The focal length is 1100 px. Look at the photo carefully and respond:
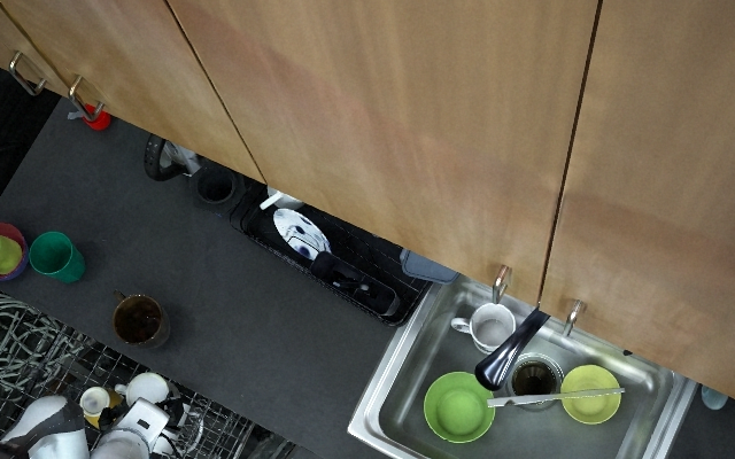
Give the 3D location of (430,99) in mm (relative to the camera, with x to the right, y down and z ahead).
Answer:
(60, -126, 1059)

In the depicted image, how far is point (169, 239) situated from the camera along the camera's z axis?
224.0 centimetres

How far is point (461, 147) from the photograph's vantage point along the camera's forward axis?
1.141 metres

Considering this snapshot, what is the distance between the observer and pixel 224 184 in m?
2.221

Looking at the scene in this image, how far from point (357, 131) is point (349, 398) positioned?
957 mm

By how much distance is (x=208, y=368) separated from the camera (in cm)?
215.0

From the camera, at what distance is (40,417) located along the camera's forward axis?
171.1 cm

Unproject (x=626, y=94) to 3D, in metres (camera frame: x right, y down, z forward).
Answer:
(0.201, -0.105, 0.852)

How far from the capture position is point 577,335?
7.239 feet

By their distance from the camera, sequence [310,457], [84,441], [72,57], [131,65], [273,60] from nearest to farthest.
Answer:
[273,60] < [131,65] < [72,57] < [84,441] < [310,457]

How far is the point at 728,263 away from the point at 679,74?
35.1cm

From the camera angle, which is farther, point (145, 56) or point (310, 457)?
point (310, 457)

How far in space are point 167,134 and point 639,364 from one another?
105.6 centimetres

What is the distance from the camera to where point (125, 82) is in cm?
154.2

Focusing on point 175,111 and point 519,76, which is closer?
point 519,76

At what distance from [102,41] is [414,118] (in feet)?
1.633

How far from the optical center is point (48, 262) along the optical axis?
2216 millimetres
